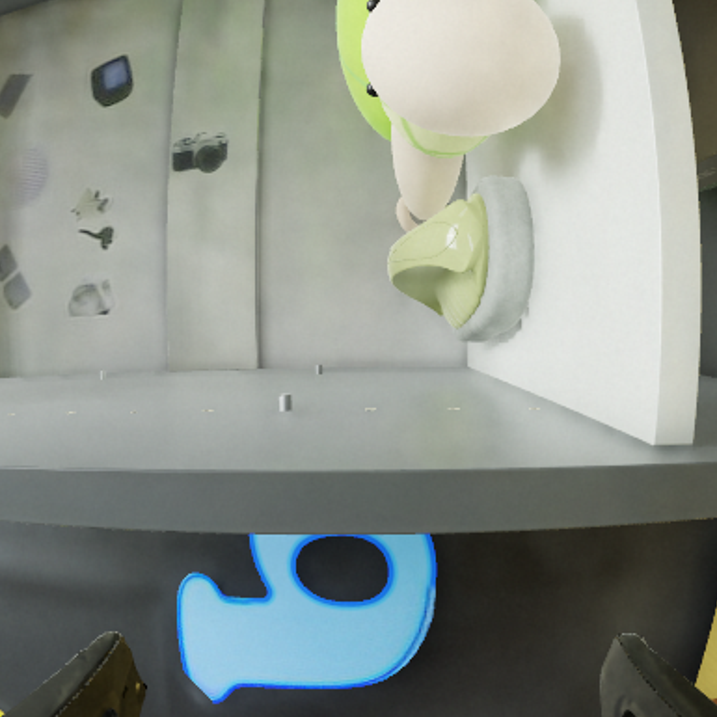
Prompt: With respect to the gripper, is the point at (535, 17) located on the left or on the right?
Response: right

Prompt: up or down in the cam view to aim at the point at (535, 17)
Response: Go up to aim at the point at (535, 17).

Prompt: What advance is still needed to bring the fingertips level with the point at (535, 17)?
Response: 13.1 centimeters forward.

